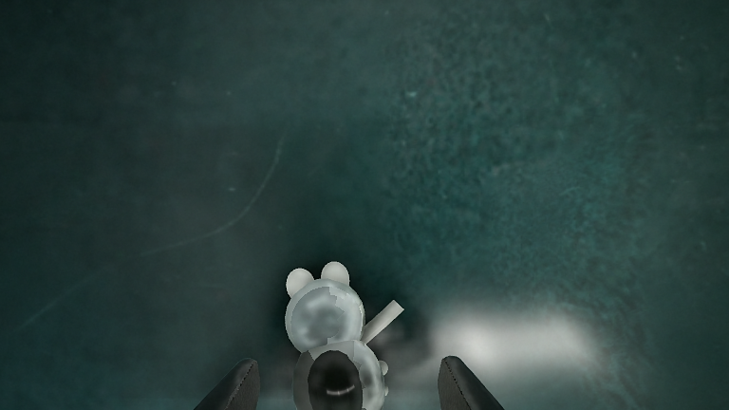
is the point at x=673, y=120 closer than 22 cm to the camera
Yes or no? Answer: yes
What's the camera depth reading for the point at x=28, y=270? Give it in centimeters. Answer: about 9.9 cm
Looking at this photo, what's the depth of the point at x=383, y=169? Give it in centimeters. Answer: about 9.9 cm
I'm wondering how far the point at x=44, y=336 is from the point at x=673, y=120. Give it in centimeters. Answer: about 21.4 cm
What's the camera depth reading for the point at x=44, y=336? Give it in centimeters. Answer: about 10.2 cm
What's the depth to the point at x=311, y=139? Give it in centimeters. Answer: about 9.7 cm
